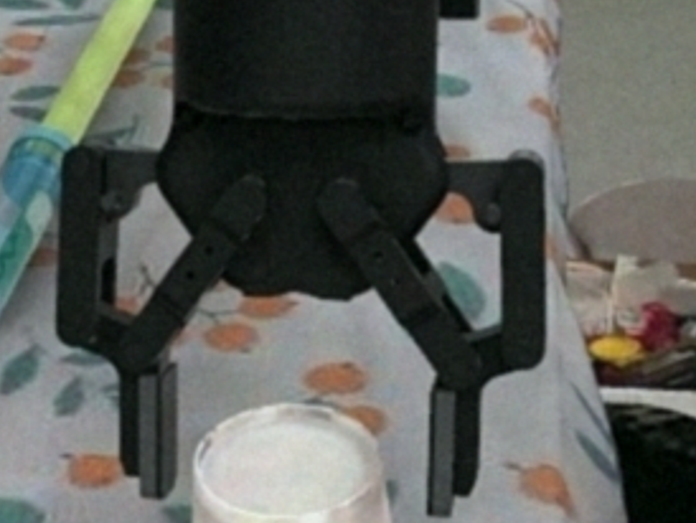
[request] closest to cam between point 270,488 and point 682,201? Answer in a sentence.
[reply] I'd say point 270,488.
[request] What is the depth value of point 483,366 in centimetres? Tell me briefly.
[reply] 53.2 cm from the camera.
[request] In the actual world, point 270,488 is how far from point 488,219 in centimetres? Tell me briefly.
[reply] Straight line: 9.9 cm.
[request] What's the camera depth reading for point 488,219 in centimetres? Tell me briefly.
[reply] Close to 52.0 cm.
[request] dist point 483,366 to point 455,463 in centimetres? Tell me briefly.
[reply] Roughly 2.9 cm.
[request] Estimate the real-world distance between point 90,229 and point 140,321. [centimetres] Tell me briefly.
[reply] ~3.0 cm
